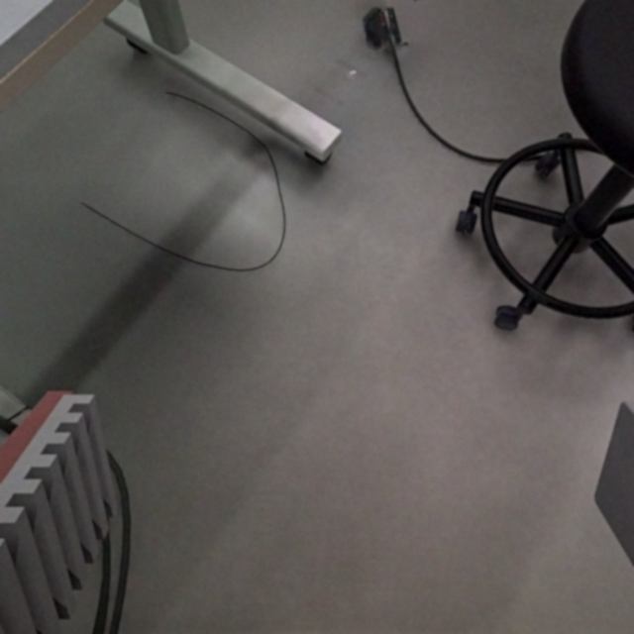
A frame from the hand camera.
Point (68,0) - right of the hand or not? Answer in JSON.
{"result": false}
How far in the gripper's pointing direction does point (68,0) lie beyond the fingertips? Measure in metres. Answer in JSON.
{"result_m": 0.370}
